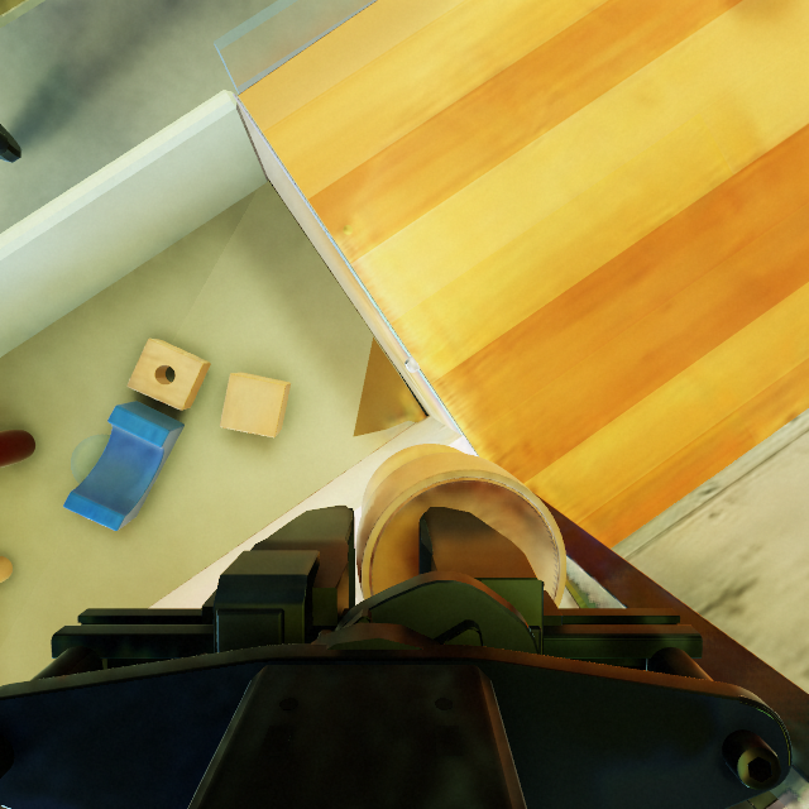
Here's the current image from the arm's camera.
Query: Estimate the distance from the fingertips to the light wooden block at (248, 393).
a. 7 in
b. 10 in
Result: a
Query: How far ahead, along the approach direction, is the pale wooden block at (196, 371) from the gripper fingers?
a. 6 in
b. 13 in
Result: a
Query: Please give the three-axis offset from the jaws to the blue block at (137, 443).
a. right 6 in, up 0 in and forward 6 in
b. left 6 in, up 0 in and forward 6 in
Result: b
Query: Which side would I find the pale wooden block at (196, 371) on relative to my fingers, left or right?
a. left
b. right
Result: a
